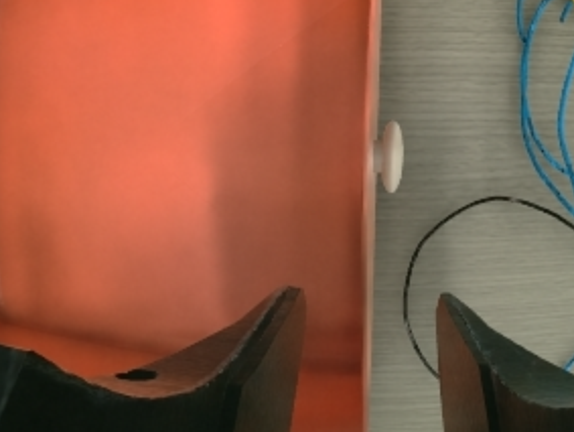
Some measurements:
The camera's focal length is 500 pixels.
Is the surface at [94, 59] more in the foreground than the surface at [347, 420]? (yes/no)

no

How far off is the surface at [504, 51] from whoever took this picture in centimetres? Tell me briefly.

Depth: 18.1 centimetres.

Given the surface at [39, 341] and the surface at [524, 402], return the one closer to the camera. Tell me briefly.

Pretty sure it's the surface at [524, 402].

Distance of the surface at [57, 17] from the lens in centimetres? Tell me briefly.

Estimated at 21.1 centimetres.

